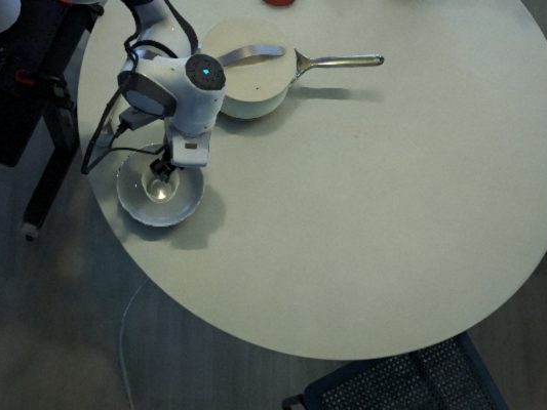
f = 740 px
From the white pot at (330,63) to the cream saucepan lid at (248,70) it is 0.2 meters.
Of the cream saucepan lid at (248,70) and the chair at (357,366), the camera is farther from the chair.
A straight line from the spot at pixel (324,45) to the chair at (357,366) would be 0.8 meters long.
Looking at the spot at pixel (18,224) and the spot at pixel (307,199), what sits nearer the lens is the spot at pixel (307,199).
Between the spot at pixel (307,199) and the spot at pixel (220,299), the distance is 0.3 meters.
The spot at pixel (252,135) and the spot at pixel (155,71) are 0.4 meters apart.
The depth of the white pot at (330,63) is 1.6 meters.
